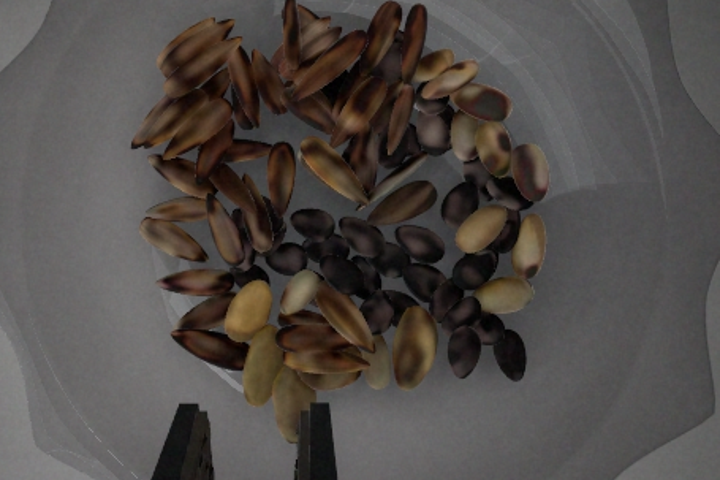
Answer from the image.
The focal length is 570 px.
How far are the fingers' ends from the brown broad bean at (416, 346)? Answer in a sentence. The brown broad bean at (416, 346) lies roughly 5.9cm from the fingertips.
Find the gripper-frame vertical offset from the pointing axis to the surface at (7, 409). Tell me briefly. Move 5.8cm down.
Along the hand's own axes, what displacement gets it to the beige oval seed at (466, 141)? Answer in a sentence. The hand-frame displacement from the fingertips to the beige oval seed at (466, 141) is 5.5cm to the right, 5.2cm up and 6.0cm forward.
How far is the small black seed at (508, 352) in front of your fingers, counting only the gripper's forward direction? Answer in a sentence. Projected onto the approach axis, the distance from the fingertips to the small black seed at (508, 352) comes to 3.3cm.
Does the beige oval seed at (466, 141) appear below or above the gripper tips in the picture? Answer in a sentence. In the picture, the beige oval seed at (466, 141) is above the gripper tips.
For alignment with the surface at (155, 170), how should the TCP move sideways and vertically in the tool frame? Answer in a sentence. The alignment correction needed for the surface at (155, 170) in the tool frame is 3.7cm to the left and 3.8cm up.
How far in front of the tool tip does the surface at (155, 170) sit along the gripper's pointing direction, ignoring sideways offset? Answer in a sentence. The approach-axis offset between the TCP and the surface at (155, 170) is 7.4cm.
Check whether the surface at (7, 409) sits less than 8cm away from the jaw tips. No
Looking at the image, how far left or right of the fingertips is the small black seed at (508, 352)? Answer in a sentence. The left-right offset of the small black seed at (508, 352) with respect to the end effector is 6.6cm to the right.
